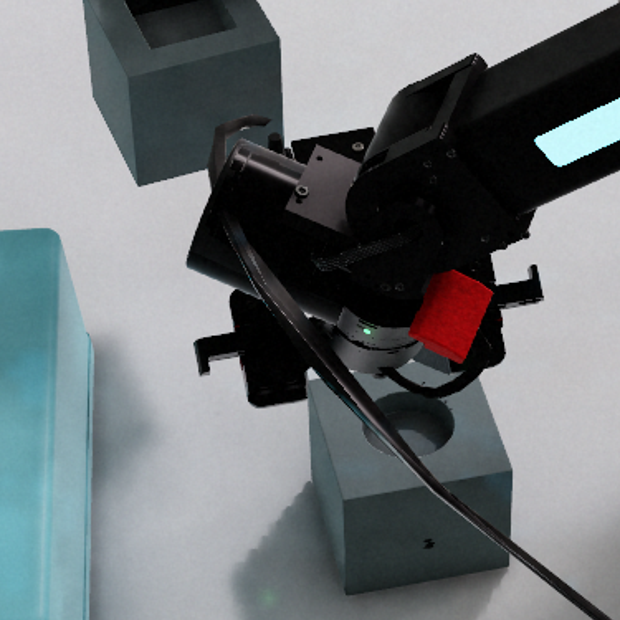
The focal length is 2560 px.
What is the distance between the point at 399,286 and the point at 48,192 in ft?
1.95

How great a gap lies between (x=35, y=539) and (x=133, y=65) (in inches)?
11.23

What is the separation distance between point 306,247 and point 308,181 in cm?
3.0

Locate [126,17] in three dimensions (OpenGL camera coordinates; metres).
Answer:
(-0.104, 0.166, -1.457)

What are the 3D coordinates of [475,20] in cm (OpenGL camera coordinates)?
(11.3, 19.9, -177.8)

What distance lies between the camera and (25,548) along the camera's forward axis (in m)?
1.30

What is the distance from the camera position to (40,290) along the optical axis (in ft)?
4.71

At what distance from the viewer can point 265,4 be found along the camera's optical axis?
1801 mm

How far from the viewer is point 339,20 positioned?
1.78 m

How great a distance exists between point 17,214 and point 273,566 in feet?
1.14

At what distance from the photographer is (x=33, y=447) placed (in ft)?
4.42

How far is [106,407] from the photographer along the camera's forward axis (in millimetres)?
1519

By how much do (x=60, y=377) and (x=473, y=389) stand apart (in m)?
0.23

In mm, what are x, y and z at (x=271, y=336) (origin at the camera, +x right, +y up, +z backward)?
(-18, -13, -1244)

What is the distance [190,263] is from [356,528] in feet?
0.88

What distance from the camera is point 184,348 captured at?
155.4 centimetres

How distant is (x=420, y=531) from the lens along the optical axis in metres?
1.38

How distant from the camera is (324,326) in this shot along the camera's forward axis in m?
1.21
